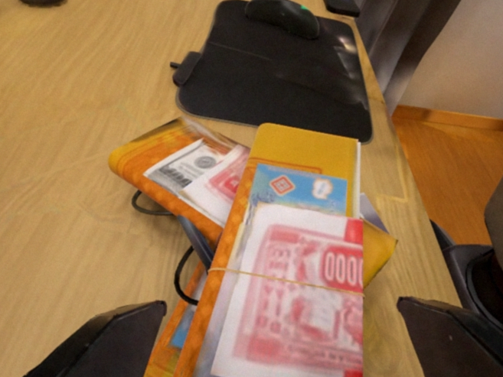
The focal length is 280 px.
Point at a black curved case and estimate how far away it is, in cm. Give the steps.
Pixel: (276, 14)
Edges: (249, 1), (319, 26)
Size in the image = sqrt((319 - 249)^2 + (26 - 1)^2) = 74 px
Real size ≈ 12.6 cm
Depth = focal length * real size / size in the image = 280 * 12.6 / 74 = 47.7 cm
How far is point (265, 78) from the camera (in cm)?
39.7
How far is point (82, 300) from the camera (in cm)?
20.5
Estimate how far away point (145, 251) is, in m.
0.233
